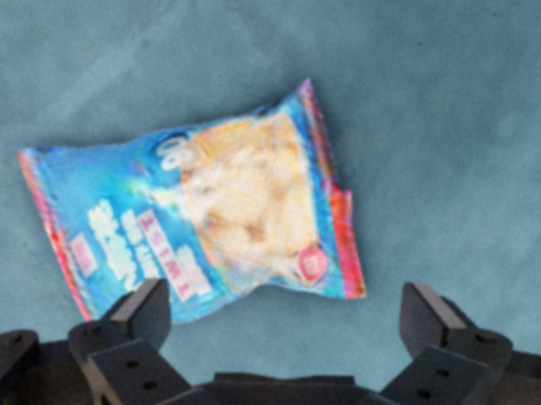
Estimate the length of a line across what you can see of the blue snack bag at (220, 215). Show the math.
Actual size: about 17.0 cm
Endpoints: (57, 256), (338, 187)
Size in the image = sqrt((338 - 57)^2 + (256 - 187)^2) = 289 px
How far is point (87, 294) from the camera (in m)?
0.248
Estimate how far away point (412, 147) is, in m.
0.231
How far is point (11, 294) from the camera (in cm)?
27.3
